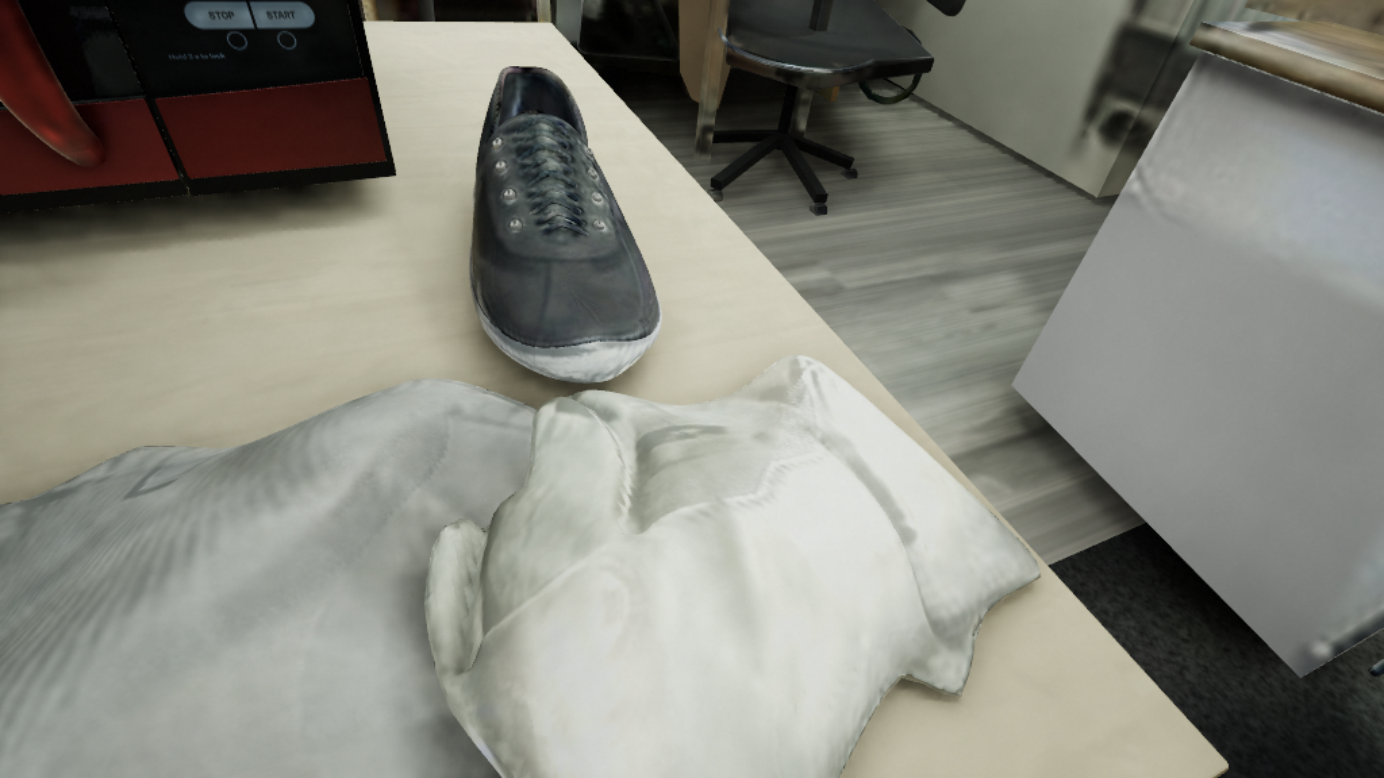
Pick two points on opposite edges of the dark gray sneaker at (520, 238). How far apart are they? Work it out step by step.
Actual size ≈ 7.7 cm
Edge pixels: (469, 261), (615, 198)
Apparent size = √((615 - 469)² + (261 - 198)²) = 159 px
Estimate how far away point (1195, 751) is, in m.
0.203
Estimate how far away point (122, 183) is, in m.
0.316
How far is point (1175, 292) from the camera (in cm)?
118.0
